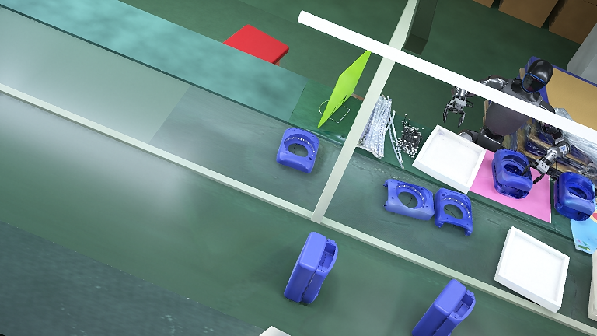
In this picture, how far from the camera is the lime green panel at pixel x=339, y=96? Answer in metres.
3.14 meters
So is the blue housing at pixel x=501, y=161 further from the camera than 1 meter, would you say?
yep
Quick one: how much further out is the white foam tray at pixel x=452, y=160 than the spot at x=195, y=278? Answer in metres.
0.85 meters
What's the length of the vector from the blue housing at pixel x=501, y=161 to the white foam tray at pixel x=452, y=160? Answer in metres.
0.24 meters
If I drew a straight line from the lime green panel at pixel x=339, y=96 to the spot at x=442, y=183, how long would it be? Answer in metres.
0.65 meters
Assess if the spot at x=475, y=327 is at a larger distance from the camera than the spot at x=442, y=183.
nope
